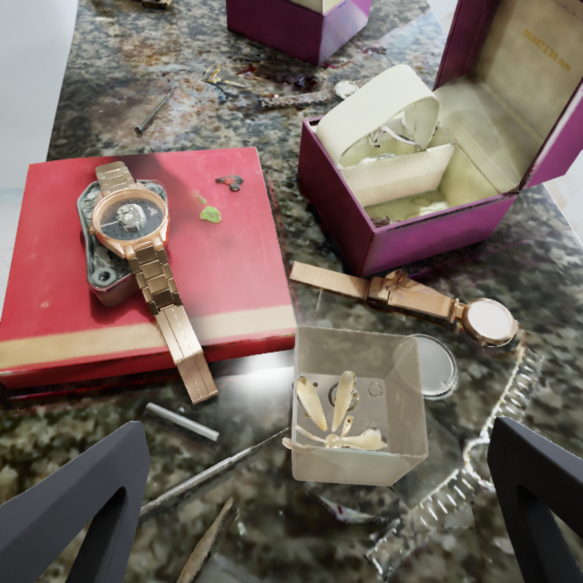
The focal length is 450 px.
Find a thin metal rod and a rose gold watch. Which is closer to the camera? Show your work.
Thin metal rod: at (170, 417), depth ~ 23.9 cm
Rose gold watch: at (486, 331), depth ~ 27.6 cm
Comparison: 23.9 < 27.6
Closer: thin metal rod
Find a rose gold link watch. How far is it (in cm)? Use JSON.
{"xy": [120, 211], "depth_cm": 25.4}
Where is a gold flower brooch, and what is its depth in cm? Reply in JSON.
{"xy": [379, 443], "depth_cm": 22.5}
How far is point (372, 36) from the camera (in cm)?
48.3
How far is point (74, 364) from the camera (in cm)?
23.4
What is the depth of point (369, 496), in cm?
22.9
